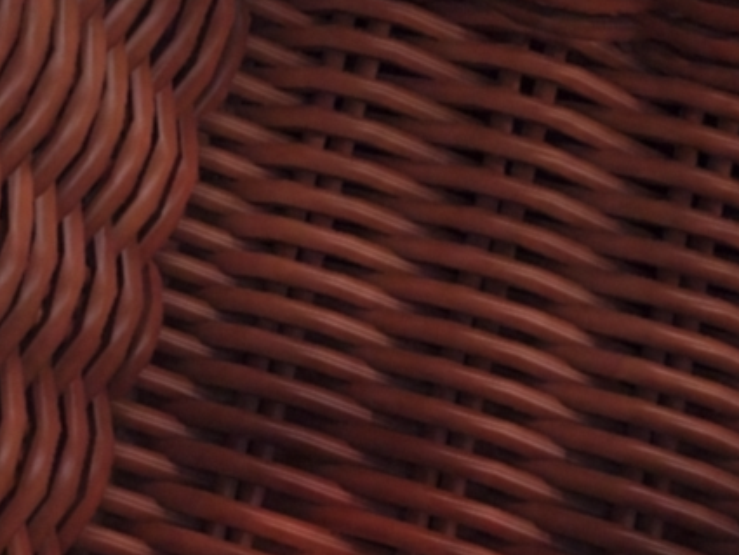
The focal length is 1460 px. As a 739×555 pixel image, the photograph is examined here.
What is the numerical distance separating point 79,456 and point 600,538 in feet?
0.195

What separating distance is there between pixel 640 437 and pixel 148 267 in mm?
62

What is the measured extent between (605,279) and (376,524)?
4.1cm

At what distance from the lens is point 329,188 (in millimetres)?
180

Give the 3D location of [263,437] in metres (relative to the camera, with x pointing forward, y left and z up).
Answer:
(0.168, 0.012, -0.018)

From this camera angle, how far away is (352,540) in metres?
0.169

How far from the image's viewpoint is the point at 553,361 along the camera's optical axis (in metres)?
0.173

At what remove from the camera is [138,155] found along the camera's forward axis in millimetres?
164

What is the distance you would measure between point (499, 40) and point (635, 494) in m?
0.061

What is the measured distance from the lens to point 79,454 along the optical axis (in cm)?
16.0

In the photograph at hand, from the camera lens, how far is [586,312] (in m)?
0.175

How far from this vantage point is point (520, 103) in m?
0.180

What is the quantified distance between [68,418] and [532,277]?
5.6 centimetres

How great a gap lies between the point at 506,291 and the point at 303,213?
1.05 inches

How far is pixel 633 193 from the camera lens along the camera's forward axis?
0.182m

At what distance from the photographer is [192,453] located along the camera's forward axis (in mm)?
169

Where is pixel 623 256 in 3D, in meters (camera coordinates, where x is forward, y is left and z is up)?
(0.177, -0.031, 0.003)

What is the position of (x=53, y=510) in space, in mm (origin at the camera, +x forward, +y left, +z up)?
(158, 34, -25)
